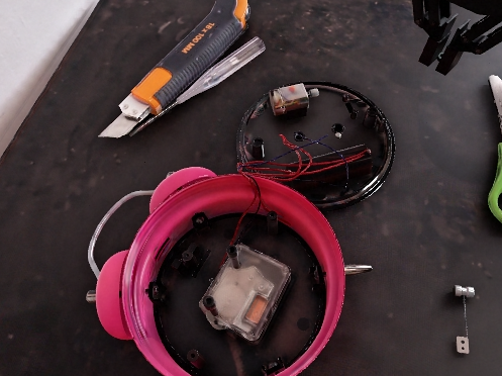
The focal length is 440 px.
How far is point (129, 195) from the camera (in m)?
0.286
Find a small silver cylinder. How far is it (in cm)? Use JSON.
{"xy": [470, 290], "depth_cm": 26.3}
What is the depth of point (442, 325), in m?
0.261
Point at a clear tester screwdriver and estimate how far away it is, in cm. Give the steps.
Position in the image: (246, 54)
Opposite edges: (129, 135), (263, 41)
Size in the image = √((263 - 129)² + (135 - 41)²) = 164 px
True size ≈ 14.0 cm
Distance = focal length × true size / size in the image = 440 × 14.0 / 164 = 37.6 cm
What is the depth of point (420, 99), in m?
0.349
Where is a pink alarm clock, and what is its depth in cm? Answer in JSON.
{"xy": [264, 312], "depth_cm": 23.8}
